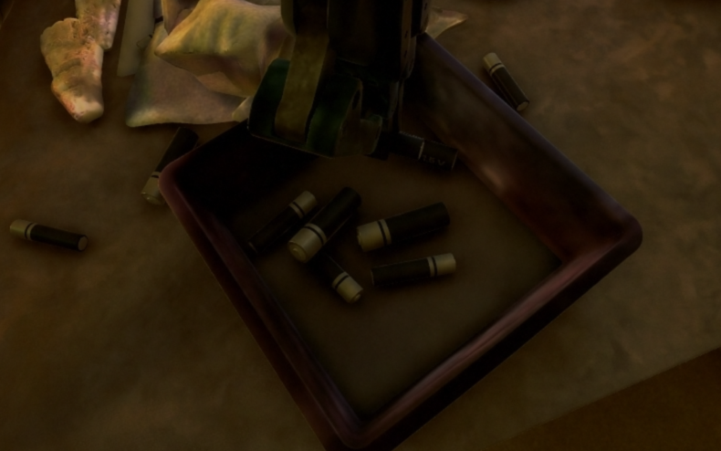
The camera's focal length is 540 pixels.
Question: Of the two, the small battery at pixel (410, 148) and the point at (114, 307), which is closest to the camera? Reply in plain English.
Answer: The small battery at pixel (410, 148) is the nearer one.

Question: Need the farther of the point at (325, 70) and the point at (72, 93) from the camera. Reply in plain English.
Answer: The point at (72, 93) is the more distant one.

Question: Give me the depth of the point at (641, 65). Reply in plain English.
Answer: Roughly 35.3 centimeters from the viewpoint.

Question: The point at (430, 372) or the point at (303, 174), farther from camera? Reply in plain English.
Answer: It would be the point at (303, 174).

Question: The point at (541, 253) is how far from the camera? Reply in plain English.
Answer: Maybe 29.0 centimeters.

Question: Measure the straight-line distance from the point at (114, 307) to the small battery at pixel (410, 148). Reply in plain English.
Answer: Around 18.2 centimeters, point to point.

